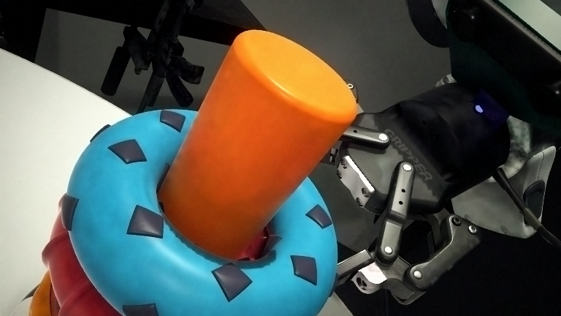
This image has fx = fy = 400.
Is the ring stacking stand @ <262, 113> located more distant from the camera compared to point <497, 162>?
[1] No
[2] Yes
1
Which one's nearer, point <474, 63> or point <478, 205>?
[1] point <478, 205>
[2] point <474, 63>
2
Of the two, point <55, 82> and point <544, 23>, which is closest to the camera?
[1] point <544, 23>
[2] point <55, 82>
1
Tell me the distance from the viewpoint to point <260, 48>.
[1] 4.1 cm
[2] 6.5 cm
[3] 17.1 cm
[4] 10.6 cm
4
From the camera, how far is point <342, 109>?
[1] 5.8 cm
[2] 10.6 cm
2
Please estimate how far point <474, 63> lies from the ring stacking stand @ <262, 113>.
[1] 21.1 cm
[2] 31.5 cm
1
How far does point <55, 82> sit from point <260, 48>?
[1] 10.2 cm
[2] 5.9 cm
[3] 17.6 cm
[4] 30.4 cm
4
